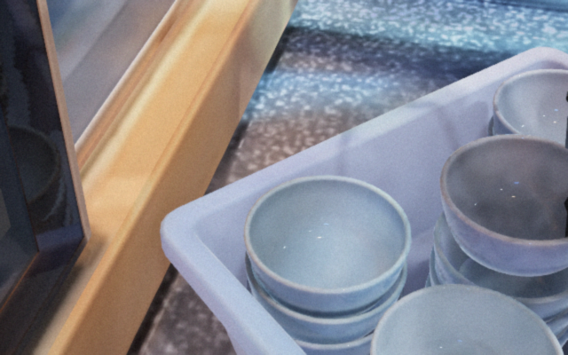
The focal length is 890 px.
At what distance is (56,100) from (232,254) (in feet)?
0.788

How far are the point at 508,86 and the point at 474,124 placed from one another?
0.051 m

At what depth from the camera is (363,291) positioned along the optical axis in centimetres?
56.1

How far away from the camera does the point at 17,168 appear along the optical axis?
430mm

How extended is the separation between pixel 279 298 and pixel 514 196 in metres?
0.194

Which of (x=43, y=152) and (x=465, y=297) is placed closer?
(x=43, y=152)

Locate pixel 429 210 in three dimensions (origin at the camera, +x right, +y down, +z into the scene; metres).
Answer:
(0.129, 0.029, 0.782)

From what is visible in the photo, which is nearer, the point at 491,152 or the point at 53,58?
the point at 53,58

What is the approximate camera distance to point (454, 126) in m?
0.755

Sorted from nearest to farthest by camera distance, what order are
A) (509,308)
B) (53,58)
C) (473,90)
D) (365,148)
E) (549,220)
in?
1. (53,58)
2. (509,308)
3. (549,220)
4. (365,148)
5. (473,90)

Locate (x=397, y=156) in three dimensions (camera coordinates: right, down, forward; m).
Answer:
(0.093, -0.017, 0.727)

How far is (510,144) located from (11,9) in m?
0.374

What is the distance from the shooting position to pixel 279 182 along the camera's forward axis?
66.1 cm

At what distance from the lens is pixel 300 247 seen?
64.6 cm

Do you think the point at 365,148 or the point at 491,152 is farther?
the point at 365,148

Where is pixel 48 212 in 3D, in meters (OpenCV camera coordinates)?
(-0.125, 0.019, 0.469)

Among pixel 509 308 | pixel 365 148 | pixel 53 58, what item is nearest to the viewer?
pixel 53 58

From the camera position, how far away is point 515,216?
0.637m

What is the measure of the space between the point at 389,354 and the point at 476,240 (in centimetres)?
9.3

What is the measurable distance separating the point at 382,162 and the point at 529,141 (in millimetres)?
130

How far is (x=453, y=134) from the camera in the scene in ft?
2.488

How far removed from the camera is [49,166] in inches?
18.18

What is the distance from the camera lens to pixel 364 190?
633mm
